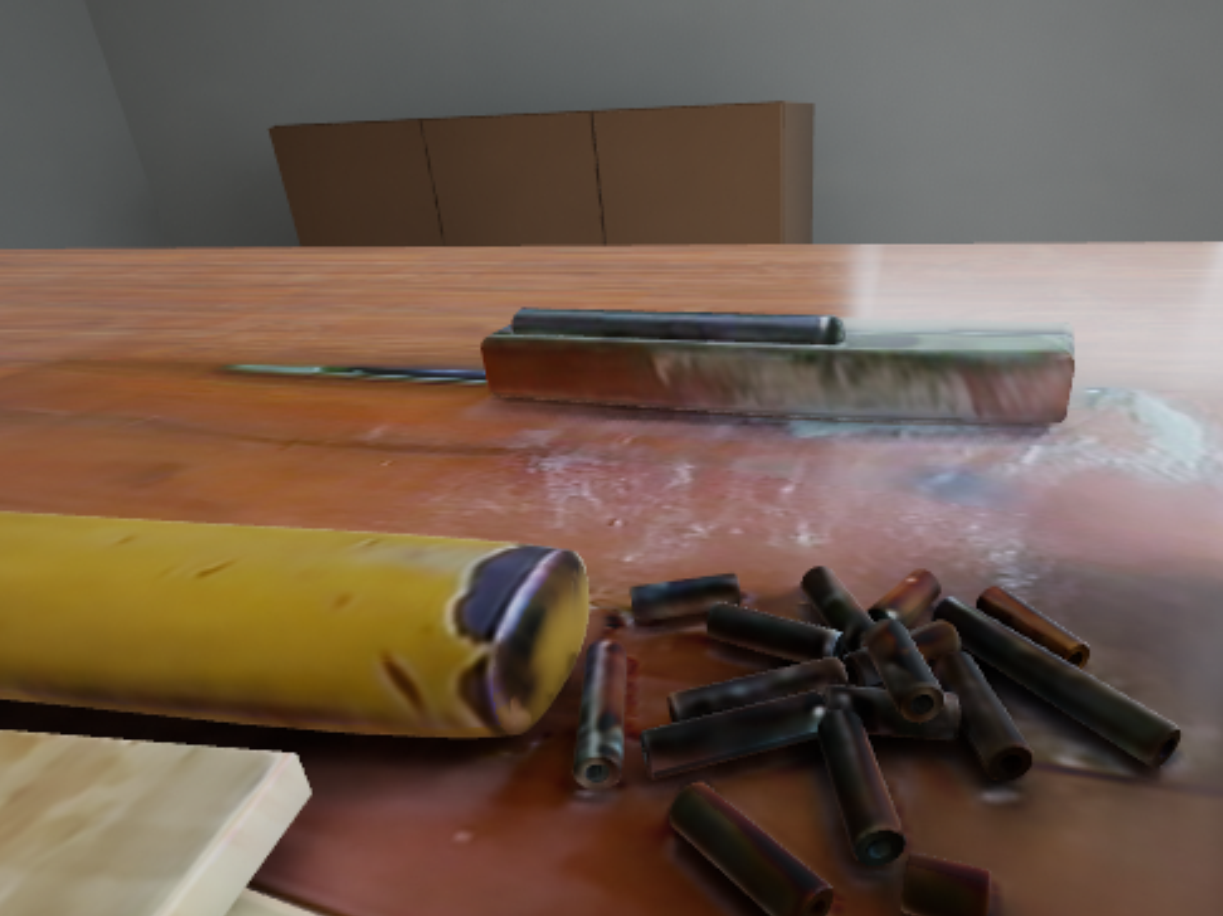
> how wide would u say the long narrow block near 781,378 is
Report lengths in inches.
Best guess: 0.9 inches.
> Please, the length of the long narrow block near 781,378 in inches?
Around 5.3 inches, longest side.
